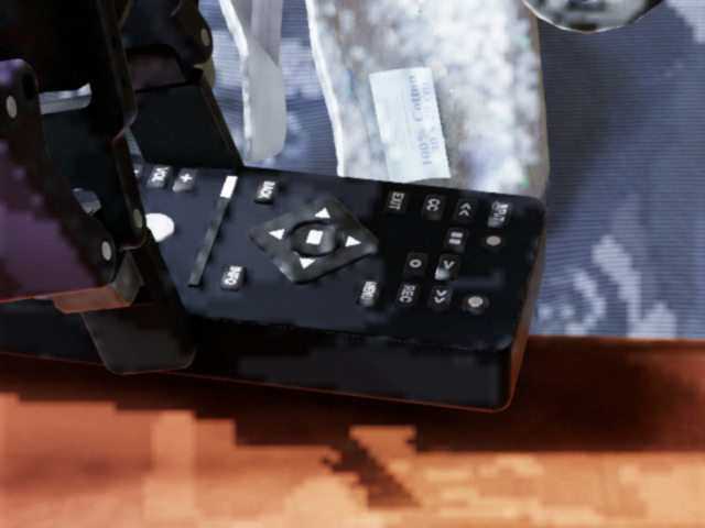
(1) Compute the depth of the spot at 568,210 in camera coordinates.
A. 101 centimetres
B. 60 centimetres
Solution: A
(2) Compute the depth of the spot at 161,152 in camera coordinates.
A. 293 centimetres
B. 66 centimetres
C. 31 centimetres
D. 139 centimetres
Solution: B
(3) Compute the depth of the spot at 262,460 in camera coordinates.
A. 110 centimetres
B. 64 centimetres
Solution: B
(4) Compute the depth of the spot at 166,75 in camera coordinates.
A. 21 centimetres
B. 65 centimetres
C. 37 centimetres
Solution: B
(5) Compute the depth of the spot at 82,233 in camera coordinates.
A. 36 centimetres
B. 90 centimetres
C. 57 centimetres
Solution: C
(6) Compute the depth of the spot at 182,470 in camera coordinates.
A. 64 centimetres
B. 26 centimetres
C. 41 centimetres
Solution: A
(7) Give the 3D distance separating the spot at 182,470 and the spot at 568,210.
A. 40 centimetres
B. 25 centimetres
Solution: A
(8) distance from camera to the spot at 534,158?
A. 157 centimetres
B. 100 centimetres
C. 63 centimetres
Solution: B
